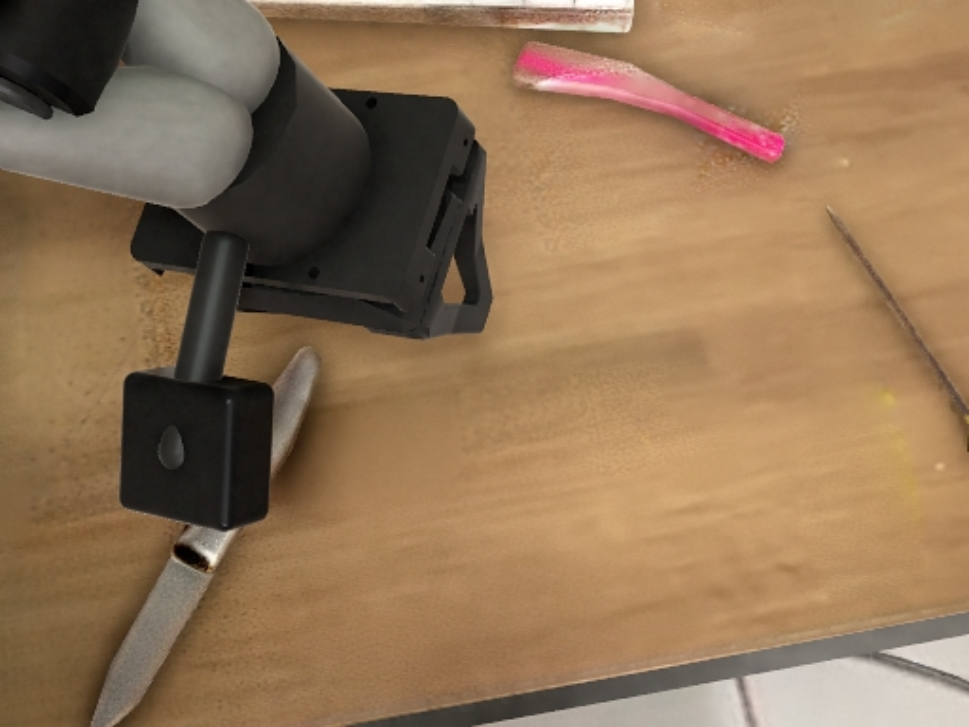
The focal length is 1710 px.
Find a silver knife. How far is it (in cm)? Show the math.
Position in the image: (201, 563)
Edges: (140, 611), (179, 633)
Size in the image = sqrt((179 - 140)^2 + (633 - 611)^2) = 45 px
Physical size ≈ 1.9 cm
Depth = focal length * physical size / size in the image = 1710 * 1.9 / 45 = 72.2 cm
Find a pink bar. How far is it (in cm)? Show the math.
Position in the image: (599, 80)
Edges: (518, 58), (781, 137)
Size in the image = sqrt((781 - 518)^2 + (137 - 58)^2) = 275 px
Physical size ≈ 12.9 cm
Depth = focal length * physical size / size in the image = 1710 * 12.9 / 275 = 80.2 cm
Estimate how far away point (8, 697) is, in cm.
69.1
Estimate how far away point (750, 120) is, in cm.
81.0
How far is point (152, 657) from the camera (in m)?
0.692
